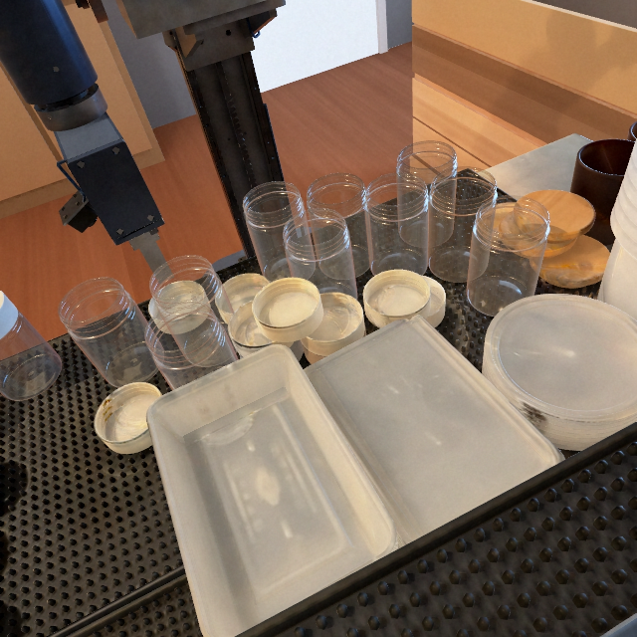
how far away is the spot at pixel (58,570) from the camera in this shot
(a) 363 mm (b) 132 mm (c) 219 mm (d) 602 mm
a

Which of the spot at pixel (635,538) and the spot at pixel (8,615) is at the front, depth-wise?
(a) the spot at pixel (8,615) (b) the spot at pixel (635,538)
b

What depth would a depth sensor at the camera report for the white lid @ (288,306)?
(a) 101 mm (b) 211 mm (c) 936 mm (d) 445 mm
d

Camera distance of the tall clear jar @ (401,227)?
(a) 209 mm (b) 447 mm
b

Which has the larger distance to the camera, the spot at pixel (600,472) or the spot at pixel (339,468)?
(a) the spot at pixel (600,472) (b) the spot at pixel (339,468)
b

How far does the white lid @ (288,306) sit from the spot at pixel (600,472)?
(a) 66 mm (b) 631 mm (c) 139 mm (d) 297 mm
d

